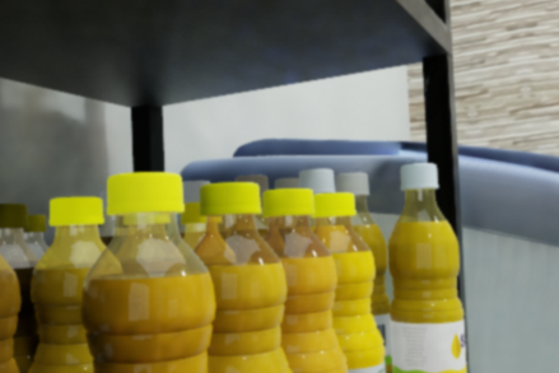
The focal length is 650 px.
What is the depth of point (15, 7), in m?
0.459
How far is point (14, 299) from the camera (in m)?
0.323
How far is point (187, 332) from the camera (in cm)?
25.0
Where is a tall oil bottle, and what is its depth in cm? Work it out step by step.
Position in the image: (431, 269)
Edge pixels: (389, 309), (462, 306)
Size in pixels = √((462 − 389)² + (309 − 306)²) = 73 px
Actual size ≈ 6.1 cm
Depth = focal length × actual size ÷ size in pixels = 650 × 6.1 ÷ 73 = 54.3 cm
